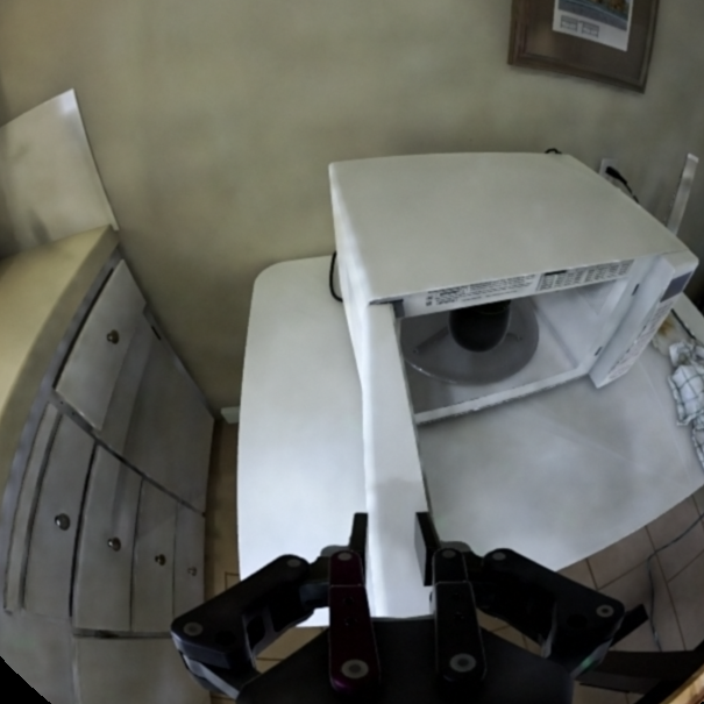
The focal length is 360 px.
(1) Is the surface at (x=544, y=233) still farther away than 200 millimetres along the line the tool tip is pointing?
Solution: yes
(2) How far the fingers are from the white microwave near (x=617, y=267)? Answer in mm. Leave out the unit.
Solution: 421
(3) Calculate the end-effector-frame translation, excluding approach, that aligns the gripper with the surface at (x=339, y=533). Answer in mm.
Solution: 60 left and 194 down
(4) The surface at (x=560, y=563): offset from the fingertips, in the hand frame? Answer in mm.
Solution: 261 right, 250 down and 242 forward
(5) Up or down, going by the wrist camera, to point the end effector at the surface at (x=544, y=233)?
Solution: up
